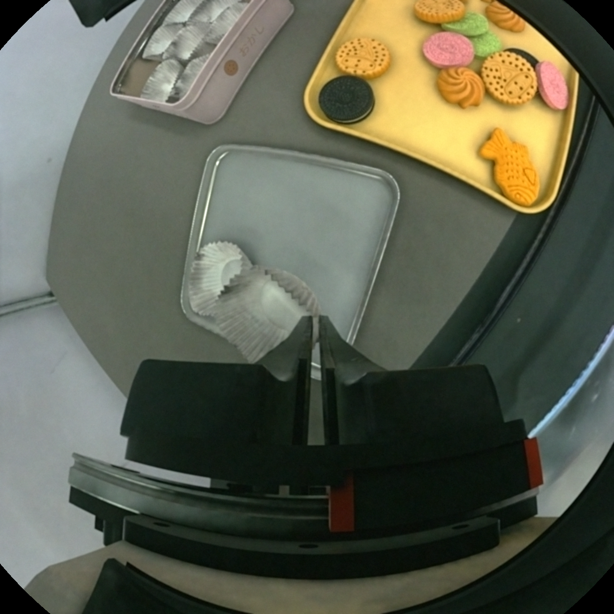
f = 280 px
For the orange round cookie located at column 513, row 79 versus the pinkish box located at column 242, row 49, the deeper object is the pinkish box.
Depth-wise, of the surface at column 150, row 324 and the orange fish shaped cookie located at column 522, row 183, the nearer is the orange fish shaped cookie located at column 522, row 183.
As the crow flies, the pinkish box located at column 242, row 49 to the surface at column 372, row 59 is 12.6 cm.
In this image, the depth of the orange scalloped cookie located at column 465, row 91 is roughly 14.1 cm.
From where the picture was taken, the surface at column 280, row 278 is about 14.9 cm away.
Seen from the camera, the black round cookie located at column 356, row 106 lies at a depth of 17.6 cm.
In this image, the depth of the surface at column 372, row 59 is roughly 16.1 cm.
